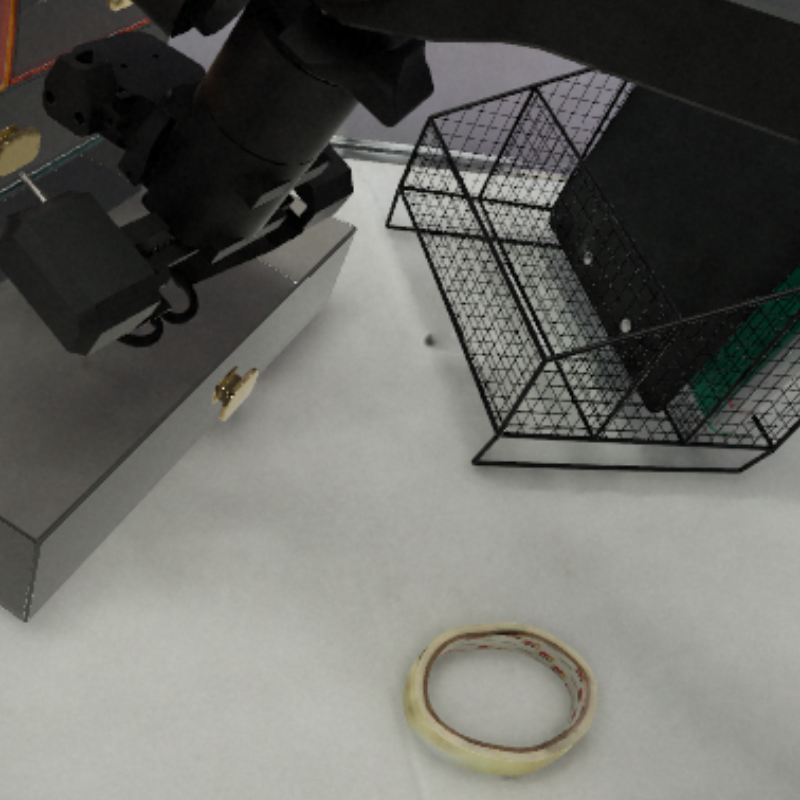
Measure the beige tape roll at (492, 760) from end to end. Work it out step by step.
Actual size ≈ 10.3 cm
Edge pixels: (406, 679), (594, 717)
Size in pixels = √((594 - 406)² + (717 - 679)²) = 192 px
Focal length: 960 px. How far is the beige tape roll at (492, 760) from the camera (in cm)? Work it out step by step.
Depth = focal length × actual size / size in pixels = 960 × 10.3 / 192 = 51.5 cm
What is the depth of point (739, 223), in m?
0.611
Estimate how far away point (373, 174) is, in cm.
85.9
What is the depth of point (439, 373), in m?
0.693
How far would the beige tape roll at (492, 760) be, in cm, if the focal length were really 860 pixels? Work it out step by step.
Depth = focal length × actual size / size in pixels = 860 × 10.3 / 192 = 46.1 cm
